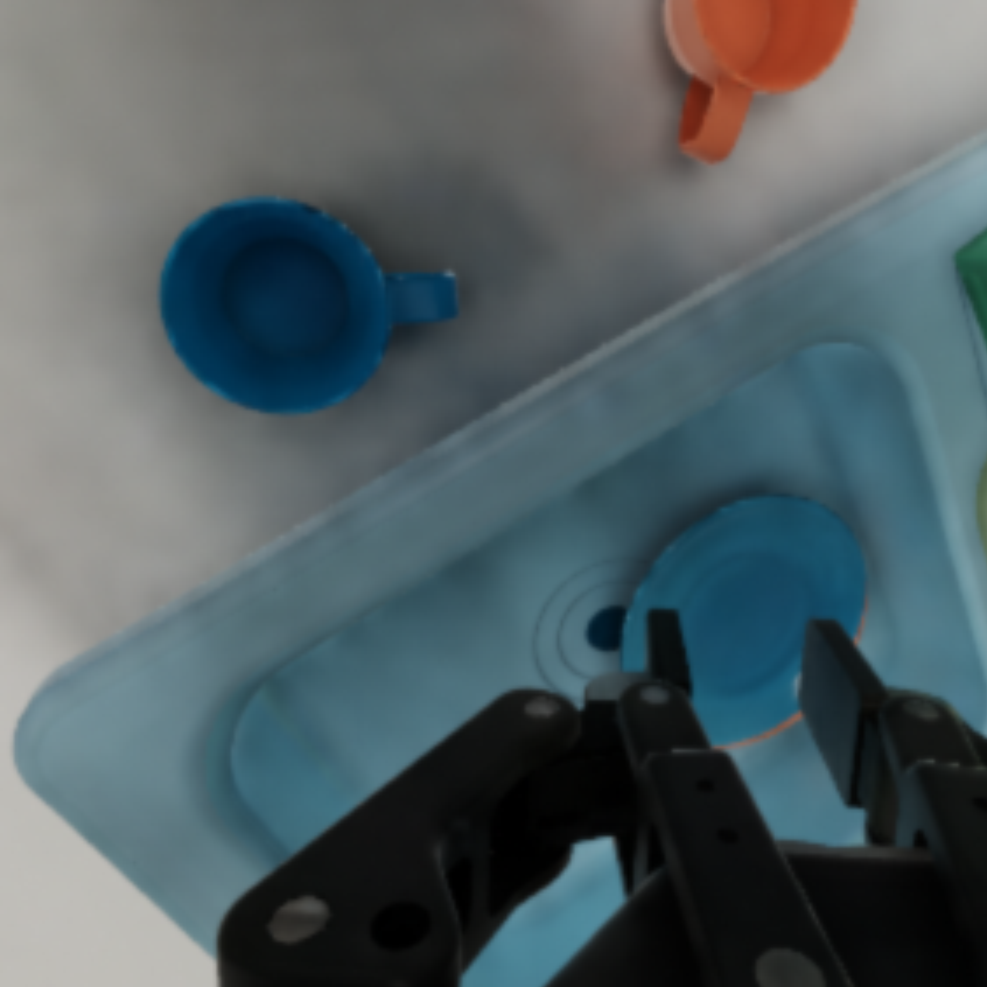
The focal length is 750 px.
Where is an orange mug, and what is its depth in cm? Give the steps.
Pixel: (747, 22)
Edges: (665, 17), (853, 17)
Apparent size = 853 - 665 = 188 px
Real size ≈ 5.8 cm
Distance = focal length * real size / apparent size = 750 * 5.8 / 188 = 23.1 cm
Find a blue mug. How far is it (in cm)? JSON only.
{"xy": [264, 264], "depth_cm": 22.4}
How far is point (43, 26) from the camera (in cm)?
19.4
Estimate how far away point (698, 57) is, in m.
0.225
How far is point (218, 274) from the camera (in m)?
0.218
